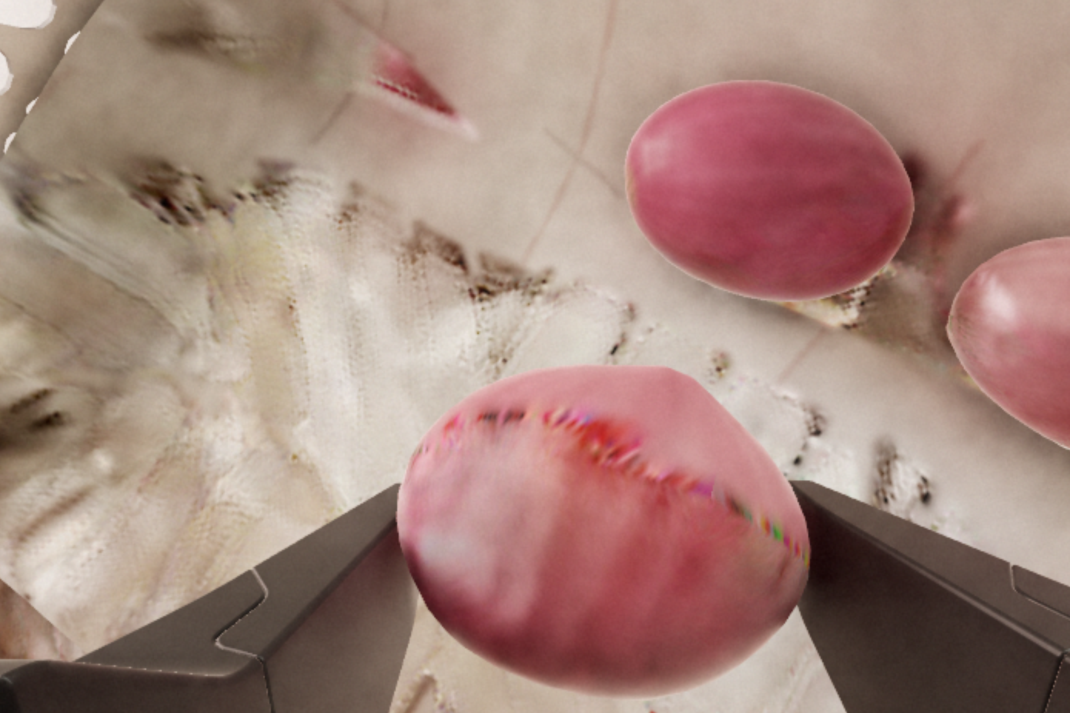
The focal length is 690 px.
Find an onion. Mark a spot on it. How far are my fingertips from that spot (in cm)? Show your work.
Where the fingertips would meet: pixel (596, 514), depth ≈ 10.8 cm
Onion: pixel (661, 490), depth ≈ 7.3 cm
Forward = object depth − fingertip depth = 7.3 − 10.8 = -3.5 cm
Right of the fingertips ≈ 0.4 cm
Down from the fingertips ≈ -0.8 cm
Distance = √(forward² + right² + down²) = √((-3.5)² + 0.4² + (-0.8)²) = 3.6 cm
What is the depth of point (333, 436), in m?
0.193
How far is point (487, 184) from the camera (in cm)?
19.5
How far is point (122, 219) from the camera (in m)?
0.191
